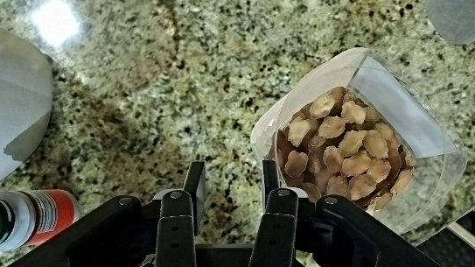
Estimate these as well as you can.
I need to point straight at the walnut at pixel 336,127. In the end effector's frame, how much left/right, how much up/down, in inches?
3.4 in to the right, then 0.7 in down.
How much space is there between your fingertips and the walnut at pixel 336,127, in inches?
Roughly 6.2 in.
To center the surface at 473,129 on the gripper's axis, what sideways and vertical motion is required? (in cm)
23.2 cm to the right, then 3.5 cm down.
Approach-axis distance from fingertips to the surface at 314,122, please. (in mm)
Roughly 154 mm.
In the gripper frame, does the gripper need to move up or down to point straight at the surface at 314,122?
Down.
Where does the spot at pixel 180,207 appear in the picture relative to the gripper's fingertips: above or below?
Below.
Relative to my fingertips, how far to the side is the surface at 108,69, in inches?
5.9 in to the left.
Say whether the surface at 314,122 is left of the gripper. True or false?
False.
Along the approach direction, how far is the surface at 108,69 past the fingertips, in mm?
Roughly 243 mm.
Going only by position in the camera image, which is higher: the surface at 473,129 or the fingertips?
The surface at 473,129.
